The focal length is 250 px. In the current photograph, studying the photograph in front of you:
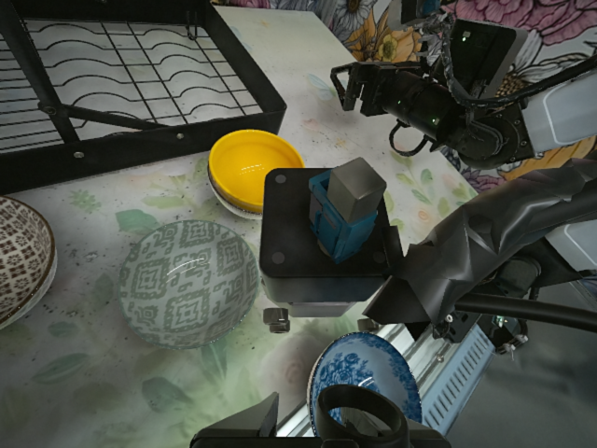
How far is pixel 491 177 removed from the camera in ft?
1.954

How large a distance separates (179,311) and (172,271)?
4.2 cm

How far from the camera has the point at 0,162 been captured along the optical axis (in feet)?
0.703

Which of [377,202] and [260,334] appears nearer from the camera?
[377,202]

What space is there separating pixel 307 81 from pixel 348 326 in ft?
1.598

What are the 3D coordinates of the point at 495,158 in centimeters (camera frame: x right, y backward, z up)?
(22.0, -28.3, 7.3)

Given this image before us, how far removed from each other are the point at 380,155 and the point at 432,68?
182 millimetres

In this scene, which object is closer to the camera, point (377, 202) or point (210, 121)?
point (377, 202)

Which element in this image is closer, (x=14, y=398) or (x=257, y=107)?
(x=14, y=398)

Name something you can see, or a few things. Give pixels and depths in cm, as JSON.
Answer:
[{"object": "black dish rack", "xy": [118, 157], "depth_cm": 27.3}, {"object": "grey patterned bowl", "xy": [169, 307], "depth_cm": 25.1}]

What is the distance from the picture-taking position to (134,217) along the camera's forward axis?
0.964 ft

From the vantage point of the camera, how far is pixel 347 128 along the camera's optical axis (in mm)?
511

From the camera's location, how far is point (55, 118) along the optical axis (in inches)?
8.43

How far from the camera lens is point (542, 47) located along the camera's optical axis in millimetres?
459

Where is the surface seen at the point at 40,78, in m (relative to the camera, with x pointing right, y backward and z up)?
(-0.191, -0.187, 0.107)

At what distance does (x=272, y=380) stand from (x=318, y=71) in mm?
600

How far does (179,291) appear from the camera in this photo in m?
0.264

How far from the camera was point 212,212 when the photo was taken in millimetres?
329
